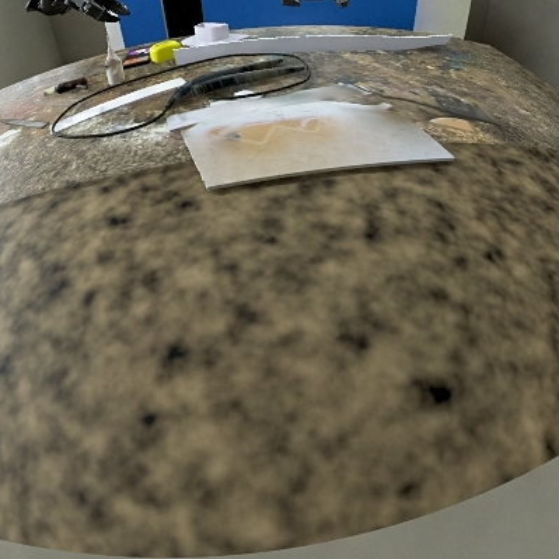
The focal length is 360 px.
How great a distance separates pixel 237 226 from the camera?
39.4 cm

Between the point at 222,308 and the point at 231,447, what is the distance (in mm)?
128

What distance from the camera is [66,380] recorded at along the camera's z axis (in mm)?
281

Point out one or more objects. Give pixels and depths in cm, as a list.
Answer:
- short white strip (73,121): 57.5 cm
- long white strip (331,41): 74.6 cm
- wide whitish sheet (296,139): 48.6 cm

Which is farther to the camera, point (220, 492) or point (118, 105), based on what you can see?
point (118, 105)

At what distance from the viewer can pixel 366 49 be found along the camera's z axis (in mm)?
786

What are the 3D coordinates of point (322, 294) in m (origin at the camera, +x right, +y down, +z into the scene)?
(0.041, 0.015, 0.338)

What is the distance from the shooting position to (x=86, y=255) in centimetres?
37.1

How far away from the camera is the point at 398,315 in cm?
32.4

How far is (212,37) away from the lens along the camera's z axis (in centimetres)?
82.3

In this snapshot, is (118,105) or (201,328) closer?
(201,328)

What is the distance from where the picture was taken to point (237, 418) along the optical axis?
26.7 cm

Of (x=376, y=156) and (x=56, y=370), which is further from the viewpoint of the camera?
(x=376, y=156)

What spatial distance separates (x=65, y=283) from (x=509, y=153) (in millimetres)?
697

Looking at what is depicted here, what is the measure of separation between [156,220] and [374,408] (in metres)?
0.312

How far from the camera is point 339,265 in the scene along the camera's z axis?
14.15 inches

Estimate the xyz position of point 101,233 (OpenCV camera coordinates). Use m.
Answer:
(-0.214, -0.057, 0.392)

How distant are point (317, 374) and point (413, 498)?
130 mm
